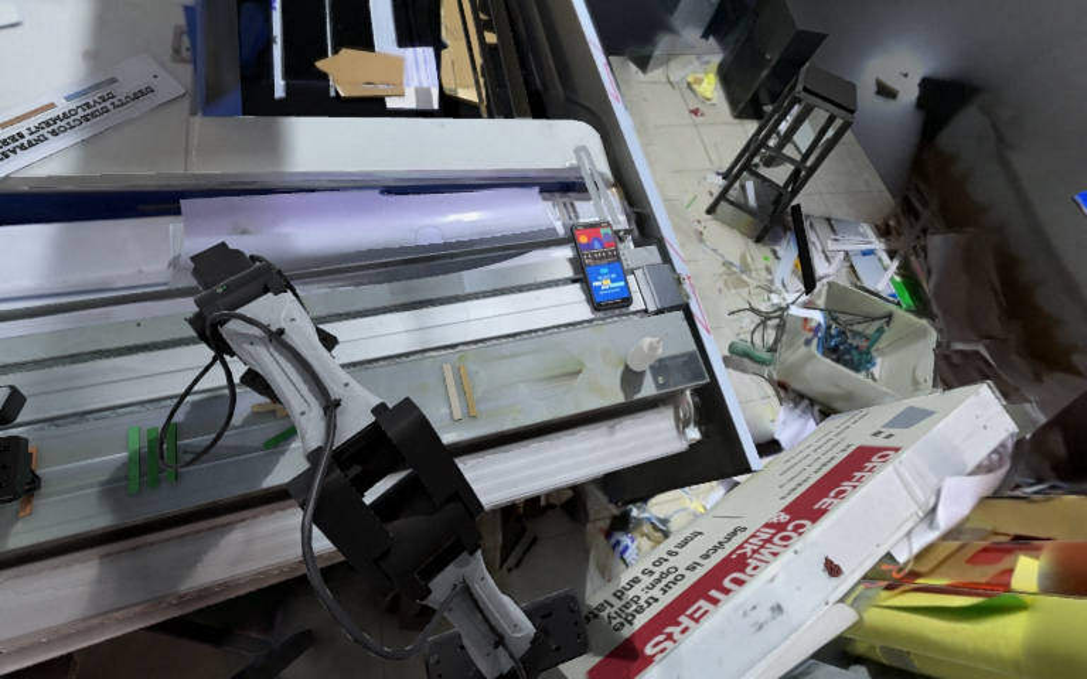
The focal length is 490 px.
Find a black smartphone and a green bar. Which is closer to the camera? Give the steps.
Black smartphone: pixel (605, 285), depth ≈ 85.1 cm
Green bar: pixel (135, 474), depth ≈ 61.5 cm
Depths: 61.5 < 85.1
Closer to the camera: green bar
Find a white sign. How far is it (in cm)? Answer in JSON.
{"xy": [84, 119], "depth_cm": 82.4}
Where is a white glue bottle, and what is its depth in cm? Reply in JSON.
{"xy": [653, 348], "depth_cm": 75.6}
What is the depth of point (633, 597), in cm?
140.0
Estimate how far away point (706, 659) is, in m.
1.06
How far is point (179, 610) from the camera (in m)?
0.67
